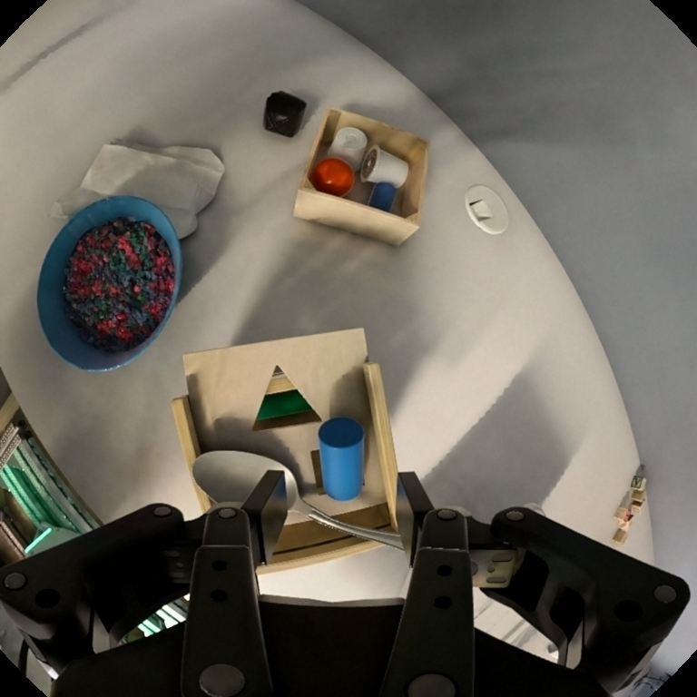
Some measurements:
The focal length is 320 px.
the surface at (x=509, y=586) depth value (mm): 64
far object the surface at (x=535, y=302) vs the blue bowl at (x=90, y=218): surface at (x=535, y=302)
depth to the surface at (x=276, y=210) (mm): 340
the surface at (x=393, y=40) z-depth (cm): 34
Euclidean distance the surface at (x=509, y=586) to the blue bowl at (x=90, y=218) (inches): 16
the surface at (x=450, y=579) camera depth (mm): 44
